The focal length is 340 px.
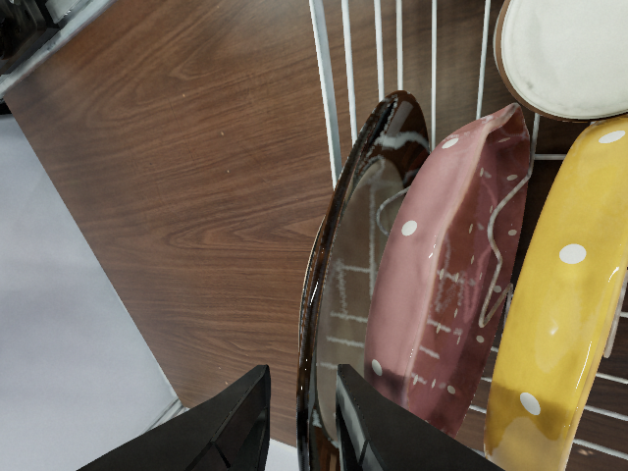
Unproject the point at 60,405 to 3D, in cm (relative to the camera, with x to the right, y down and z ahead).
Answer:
(-48.8, 32.7, 66.1)

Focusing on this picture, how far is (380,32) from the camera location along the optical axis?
20.1 centimetres

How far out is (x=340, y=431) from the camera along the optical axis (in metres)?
0.107

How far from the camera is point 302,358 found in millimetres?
99

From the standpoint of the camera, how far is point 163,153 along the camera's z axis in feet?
1.407

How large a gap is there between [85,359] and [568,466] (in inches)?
31.65

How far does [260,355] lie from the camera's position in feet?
1.754

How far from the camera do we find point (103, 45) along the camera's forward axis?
0.394 m

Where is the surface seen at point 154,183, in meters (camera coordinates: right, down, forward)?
(-0.216, -0.071, 0.465)

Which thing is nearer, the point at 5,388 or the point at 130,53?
the point at 130,53

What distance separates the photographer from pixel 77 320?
69.1 centimetres

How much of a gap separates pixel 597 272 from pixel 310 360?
8.4 cm

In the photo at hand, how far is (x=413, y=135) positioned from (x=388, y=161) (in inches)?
1.28

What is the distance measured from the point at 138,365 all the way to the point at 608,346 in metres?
0.859

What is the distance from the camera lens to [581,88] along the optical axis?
127mm

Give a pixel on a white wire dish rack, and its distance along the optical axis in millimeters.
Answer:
(336, 170), 188 millimeters

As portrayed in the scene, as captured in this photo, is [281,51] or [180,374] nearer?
[281,51]
